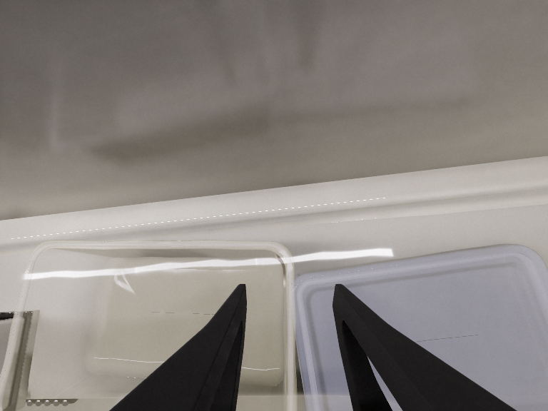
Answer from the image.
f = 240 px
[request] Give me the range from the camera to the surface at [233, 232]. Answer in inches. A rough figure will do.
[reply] From the lens, the surface at [233, 232] is about 6 inches away.
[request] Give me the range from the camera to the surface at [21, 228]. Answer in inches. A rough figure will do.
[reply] From the lens, the surface at [21, 228] is about 6 inches away.
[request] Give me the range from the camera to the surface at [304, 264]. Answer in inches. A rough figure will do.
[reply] From the lens, the surface at [304, 264] is about 6 inches away.
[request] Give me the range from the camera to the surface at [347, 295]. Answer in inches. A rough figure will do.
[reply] From the lens, the surface at [347, 295] is about 4 inches away.
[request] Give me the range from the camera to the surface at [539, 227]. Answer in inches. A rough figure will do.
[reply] From the lens, the surface at [539, 227] is about 5 inches away.
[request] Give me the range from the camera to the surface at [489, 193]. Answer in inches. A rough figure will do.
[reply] From the lens, the surface at [489, 193] is about 5 inches away.
